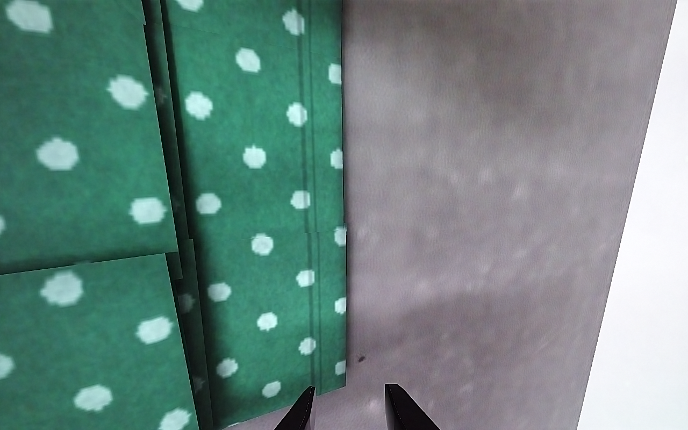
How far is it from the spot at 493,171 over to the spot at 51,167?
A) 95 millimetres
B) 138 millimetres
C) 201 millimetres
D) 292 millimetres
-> C
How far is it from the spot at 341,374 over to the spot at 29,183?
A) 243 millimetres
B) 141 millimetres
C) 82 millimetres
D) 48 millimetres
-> B
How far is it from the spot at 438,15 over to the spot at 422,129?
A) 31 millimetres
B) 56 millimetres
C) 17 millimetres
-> B
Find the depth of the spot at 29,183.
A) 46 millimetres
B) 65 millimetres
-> B
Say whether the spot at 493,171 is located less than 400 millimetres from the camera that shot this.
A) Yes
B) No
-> A
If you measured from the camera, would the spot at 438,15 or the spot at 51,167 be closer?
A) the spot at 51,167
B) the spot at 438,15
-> A
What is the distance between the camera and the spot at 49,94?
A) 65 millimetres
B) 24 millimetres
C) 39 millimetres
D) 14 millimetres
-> A
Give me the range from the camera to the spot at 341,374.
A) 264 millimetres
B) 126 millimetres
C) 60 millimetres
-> B
